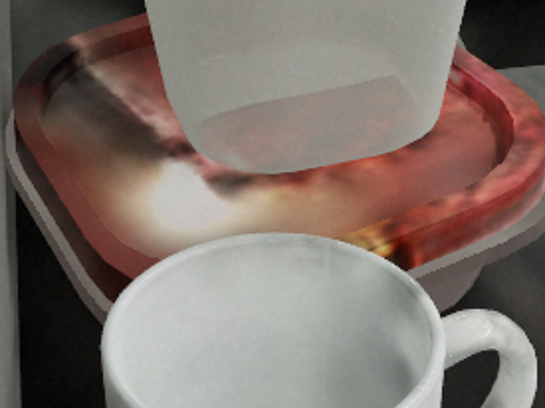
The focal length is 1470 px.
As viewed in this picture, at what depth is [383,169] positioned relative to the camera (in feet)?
1.520

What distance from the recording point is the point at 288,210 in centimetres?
44.6

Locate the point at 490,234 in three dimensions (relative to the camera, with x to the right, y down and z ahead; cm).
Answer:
(6.6, 0.9, 44.3)

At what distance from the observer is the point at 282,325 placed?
386 mm

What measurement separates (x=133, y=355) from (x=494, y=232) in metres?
0.134

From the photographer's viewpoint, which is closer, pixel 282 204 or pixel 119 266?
pixel 119 266

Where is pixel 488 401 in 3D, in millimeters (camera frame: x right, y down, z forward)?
(57, 52, 388)

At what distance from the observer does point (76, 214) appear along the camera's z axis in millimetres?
435

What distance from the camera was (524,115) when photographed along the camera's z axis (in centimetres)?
47.4

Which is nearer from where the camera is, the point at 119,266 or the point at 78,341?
the point at 119,266

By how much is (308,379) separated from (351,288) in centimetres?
3.7

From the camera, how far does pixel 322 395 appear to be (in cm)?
39.7

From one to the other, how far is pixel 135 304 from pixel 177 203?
99 mm

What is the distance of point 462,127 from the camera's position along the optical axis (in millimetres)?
482

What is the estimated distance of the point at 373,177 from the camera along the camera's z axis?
1.508ft

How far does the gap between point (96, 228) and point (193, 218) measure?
0.103ft
